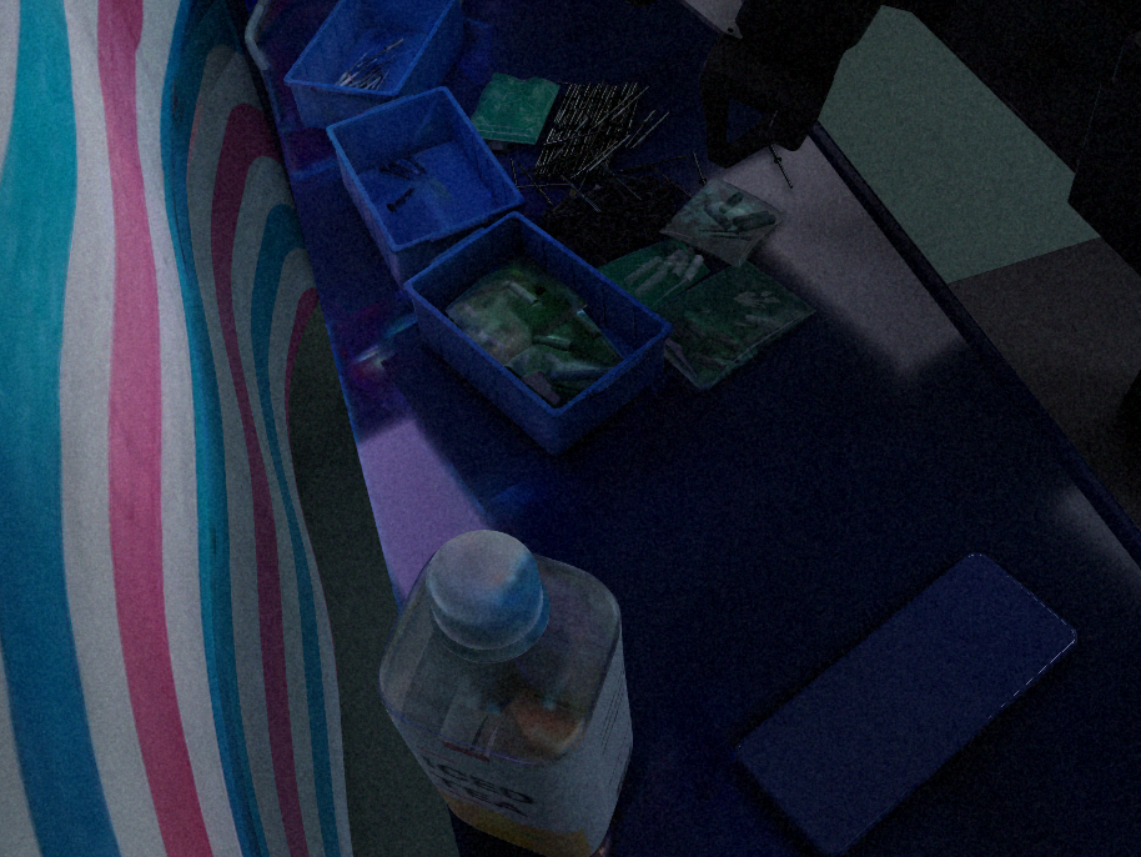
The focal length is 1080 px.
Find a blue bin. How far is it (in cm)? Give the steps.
Position in the image: (638, 342)
Edges: (451, 247), (626, 403)
Size in pixels = sqrt((626 - 451)**2 + (403 - 247)**2) = 234 px
Actual size ~ 14.7 cm
Depth = focal length * actual size / size in pixels = 1080 * 14.7 / 234 = 67.8 cm
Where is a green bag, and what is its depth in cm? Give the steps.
Position in the image: (720, 226)
Edges: (686, 203), (762, 241)
Size in pixels = sqrt((762 - 686)**2 + (241 - 203)**2) = 85 px
Actual size ~ 5.8 cm
Depth = focal length * actual size / size in pixels = 1080 * 5.8 / 85 = 73.7 cm
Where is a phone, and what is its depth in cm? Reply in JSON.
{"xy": [830, 746], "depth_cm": 50.1}
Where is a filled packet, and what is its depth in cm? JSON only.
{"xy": [572, 351], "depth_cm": 64.2}
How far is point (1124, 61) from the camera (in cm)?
39.1
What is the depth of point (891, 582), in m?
0.56
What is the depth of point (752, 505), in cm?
59.4
